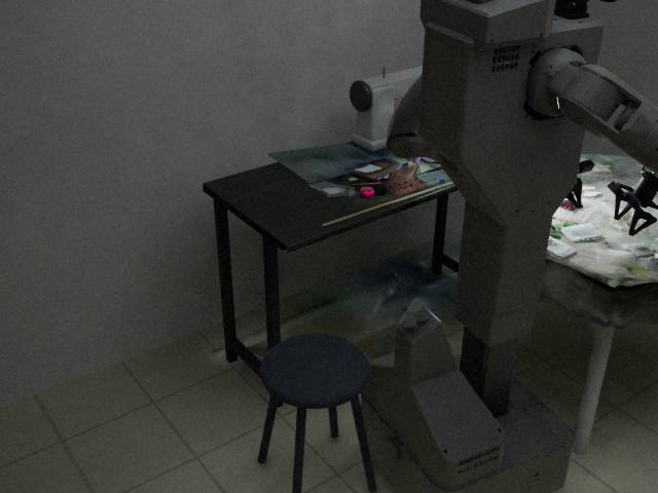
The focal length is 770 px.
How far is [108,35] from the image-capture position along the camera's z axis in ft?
7.939

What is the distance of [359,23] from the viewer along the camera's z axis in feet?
9.803

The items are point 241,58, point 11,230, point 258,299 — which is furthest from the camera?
point 258,299

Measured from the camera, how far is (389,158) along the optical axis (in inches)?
109.07

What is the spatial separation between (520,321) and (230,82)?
1339 mm

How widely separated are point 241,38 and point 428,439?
4.977 ft

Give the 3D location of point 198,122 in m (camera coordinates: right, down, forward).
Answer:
(-0.465, -0.443, 2.745)

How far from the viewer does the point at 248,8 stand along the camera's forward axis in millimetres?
2675

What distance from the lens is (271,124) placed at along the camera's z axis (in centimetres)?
293.9

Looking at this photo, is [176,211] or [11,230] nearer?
[11,230]

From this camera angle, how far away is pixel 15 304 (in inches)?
102.81

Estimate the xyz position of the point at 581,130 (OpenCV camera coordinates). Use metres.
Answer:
(0.629, -0.288, 1.910)

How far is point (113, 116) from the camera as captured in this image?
8.340 ft

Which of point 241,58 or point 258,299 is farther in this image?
point 258,299

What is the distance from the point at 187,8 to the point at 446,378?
1.460 meters

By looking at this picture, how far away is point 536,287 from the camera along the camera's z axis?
6.914 ft

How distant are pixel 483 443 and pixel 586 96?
98.5cm
